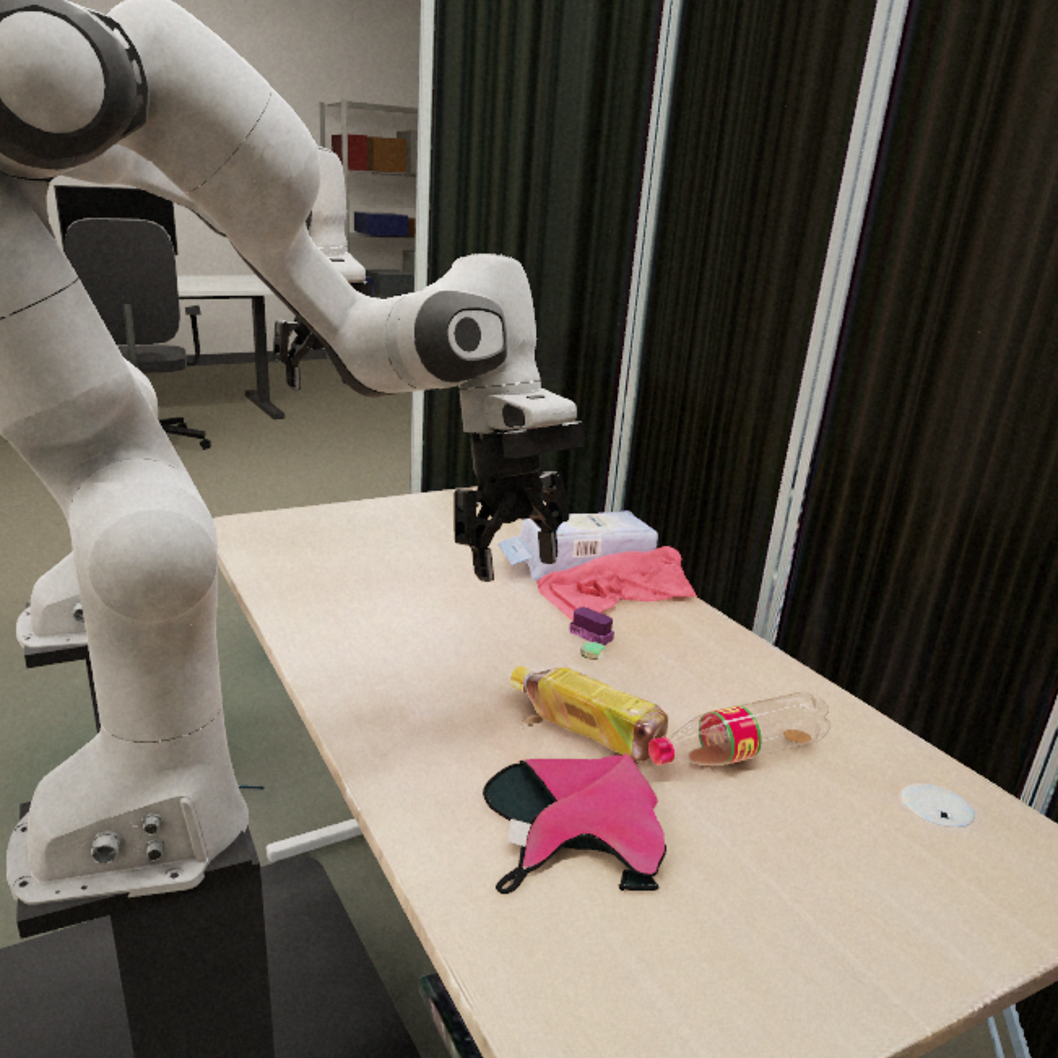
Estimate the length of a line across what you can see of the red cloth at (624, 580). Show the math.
True size: about 24.3 cm
Edge pixels: (544, 596), (682, 569)
Apparent size = sqrt((682 - 544)^2 + (596 - 569)^2) = 141 px
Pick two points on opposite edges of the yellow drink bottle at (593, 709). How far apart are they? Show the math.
True size: about 6.7 cm
Edge pixels: (583, 734), (604, 684)
Apparent size = sqrt((604 - 583)^2 + (734 - 684)^2) = 54 px
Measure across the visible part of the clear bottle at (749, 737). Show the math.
True size: about 6.1 cm
Edge pixels: (742, 705), (754, 757)
Apparent size = sqrt((754 - 742)^2 + (757 - 705)^2) = 53 px
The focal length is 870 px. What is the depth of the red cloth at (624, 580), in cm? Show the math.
Depth = focal length * true size / apparent size = 870 * 24.3 / 141 = 149.9 cm
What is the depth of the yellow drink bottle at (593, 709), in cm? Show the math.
Depth = focal length * true size / apparent size = 870 * 6.7 / 54 = 107.9 cm
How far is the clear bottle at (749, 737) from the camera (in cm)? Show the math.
Depth = focal length * true size / apparent size = 870 * 6.1 / 53 = 100.1 cm
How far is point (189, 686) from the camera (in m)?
0.781
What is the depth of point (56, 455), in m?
0.714
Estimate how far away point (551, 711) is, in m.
1.099
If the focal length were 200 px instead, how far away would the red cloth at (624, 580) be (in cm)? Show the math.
Depth = focal length * true size / apparent size = 200 * 24.3 / 141 = 34.5 cm
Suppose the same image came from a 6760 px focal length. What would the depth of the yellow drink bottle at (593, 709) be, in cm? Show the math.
Depth = focal length * true size / apparent size = 6760 * 6.7 / 54 = 838.7 cm
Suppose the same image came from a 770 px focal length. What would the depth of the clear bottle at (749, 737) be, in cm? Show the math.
Depth = focal length * true size / apparent size = 770 * 6.1 / 53 = 88.6 cm
